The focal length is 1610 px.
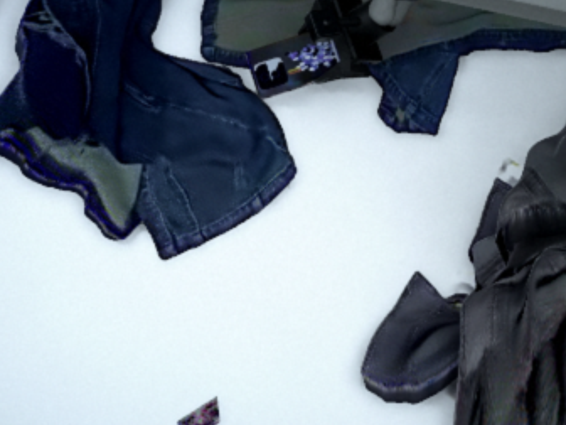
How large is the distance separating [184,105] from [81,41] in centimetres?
18.2

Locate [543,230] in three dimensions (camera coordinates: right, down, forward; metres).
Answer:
(0.366, 0.025, 2.275)

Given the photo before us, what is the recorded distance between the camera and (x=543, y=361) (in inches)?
86.09

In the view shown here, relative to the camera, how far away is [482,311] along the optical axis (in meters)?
2.265

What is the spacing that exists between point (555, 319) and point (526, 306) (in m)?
0.054

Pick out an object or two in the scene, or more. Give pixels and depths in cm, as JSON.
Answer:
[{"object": "blue denim garment", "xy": [105, 122], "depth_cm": 241.7}]

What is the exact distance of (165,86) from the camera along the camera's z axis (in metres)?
2.457

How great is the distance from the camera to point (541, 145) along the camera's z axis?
227.8cm

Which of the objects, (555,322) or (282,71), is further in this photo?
(282,71)

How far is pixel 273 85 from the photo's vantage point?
238.7cm

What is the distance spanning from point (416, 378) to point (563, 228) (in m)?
0.298

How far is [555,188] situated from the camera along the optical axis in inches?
87.41

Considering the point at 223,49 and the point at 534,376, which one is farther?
the point at 223,49

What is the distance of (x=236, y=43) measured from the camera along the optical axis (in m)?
2.473

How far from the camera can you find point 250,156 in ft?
7.969

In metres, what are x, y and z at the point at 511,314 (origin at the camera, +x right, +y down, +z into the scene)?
(0.316, 0.141, 2.235)

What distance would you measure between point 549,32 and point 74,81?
72.3 cm
